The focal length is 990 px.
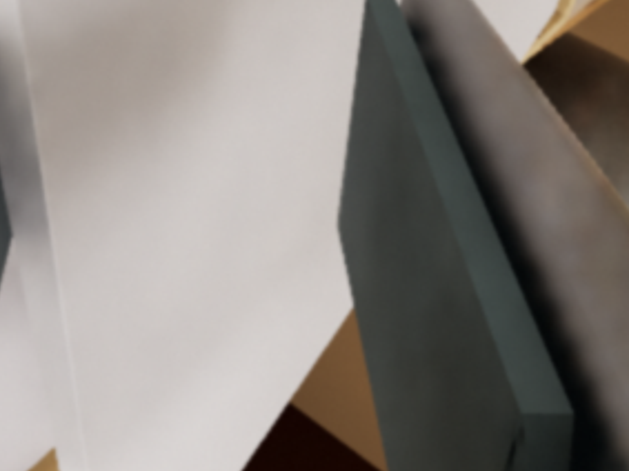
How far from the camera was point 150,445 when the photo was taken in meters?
0.12

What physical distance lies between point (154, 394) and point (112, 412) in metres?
0.01

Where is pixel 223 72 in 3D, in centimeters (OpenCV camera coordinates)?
(-0.9, -1.5, 9.4)

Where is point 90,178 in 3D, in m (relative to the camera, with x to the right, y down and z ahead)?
(-0.018, -0.005, 0.078)

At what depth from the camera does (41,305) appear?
0.281ft

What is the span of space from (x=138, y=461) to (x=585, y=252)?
0.09m

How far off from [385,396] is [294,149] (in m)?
0.07

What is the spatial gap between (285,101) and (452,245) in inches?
2.64

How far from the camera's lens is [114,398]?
0.347 feet

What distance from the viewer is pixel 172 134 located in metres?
0.09

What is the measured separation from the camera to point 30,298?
8.6cm

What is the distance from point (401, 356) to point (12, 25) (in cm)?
3.1

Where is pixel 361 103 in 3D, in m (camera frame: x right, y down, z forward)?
(0.003, -0.010, 0.074)

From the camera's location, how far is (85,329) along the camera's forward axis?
0.297 ft

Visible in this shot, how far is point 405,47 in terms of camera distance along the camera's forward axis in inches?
2.59

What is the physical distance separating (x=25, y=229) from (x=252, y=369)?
0.08 meters

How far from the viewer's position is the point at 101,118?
76 mm

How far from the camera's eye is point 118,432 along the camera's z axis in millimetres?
112
